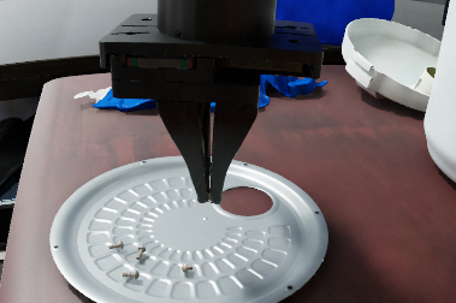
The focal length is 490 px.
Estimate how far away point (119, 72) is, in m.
0.204
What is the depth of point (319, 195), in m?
0.383
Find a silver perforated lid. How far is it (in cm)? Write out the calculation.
Location: (150, 201)
Endpoints: (50, 239), (328, 239)
Span in the image = 328 - 50 = 278 px
Actual span: about 18.4 cm
Depth = focal length * actual span / span in the image = 490 * 18.4 / 278 = 32.4 cm
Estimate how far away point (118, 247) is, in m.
0.304
